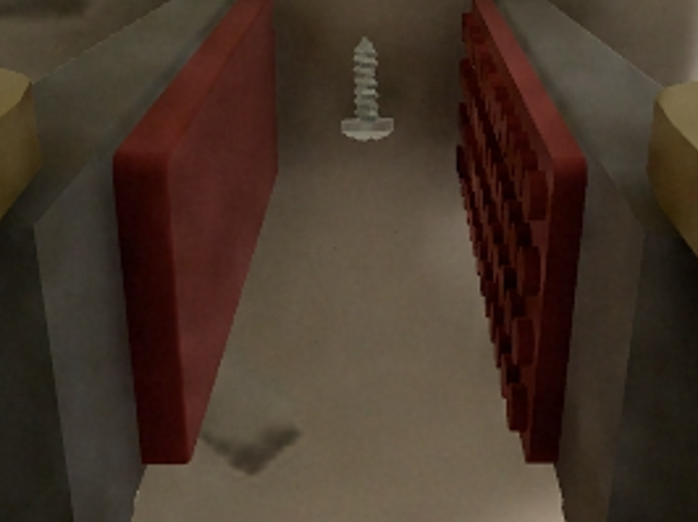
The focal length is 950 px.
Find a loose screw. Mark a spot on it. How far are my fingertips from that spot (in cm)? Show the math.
Where the fingertips would meet: pixel (366, 92), depth ≈ 10.7 cm
Loose screw: pixel (366, 85), depth ≈ 10.7 cm
Ahead = object depth − fingertip depth = 10.7 − 10.7 = 0.0 cm
Right of the fingertips ≈ 0.0 cm
Down from the fingertips ≈ -0.1 cm
Total distance = √(ahead² + right² + down²) = √(0.0² + 0.0² + (-0.1)²) = 0.1 cm
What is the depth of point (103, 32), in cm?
10.8
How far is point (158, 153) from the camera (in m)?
0.054
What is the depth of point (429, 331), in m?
0.124
